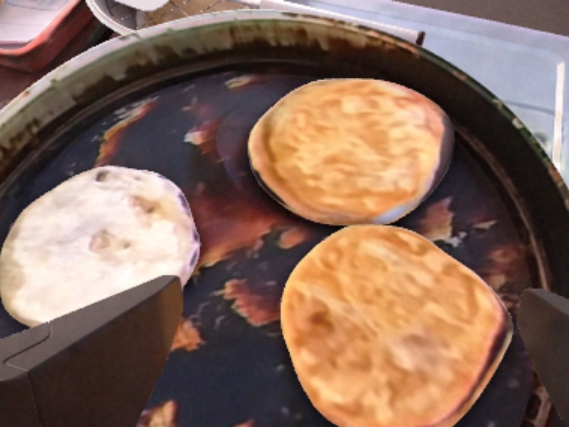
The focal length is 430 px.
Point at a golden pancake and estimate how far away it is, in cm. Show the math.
Location: (412, 339)
Opposite edges: (292, 270), (477, 398)
Apparent size = √((477 - 292)² + (398 - 270)²) = 225 px
True size ≈ 17.7 cm
Depth = focal length · true size / apparent size = 430 · 17.7 / 225 = 33.8 cm
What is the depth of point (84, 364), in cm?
7.0
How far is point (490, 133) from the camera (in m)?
0.424
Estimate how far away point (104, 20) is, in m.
0.478
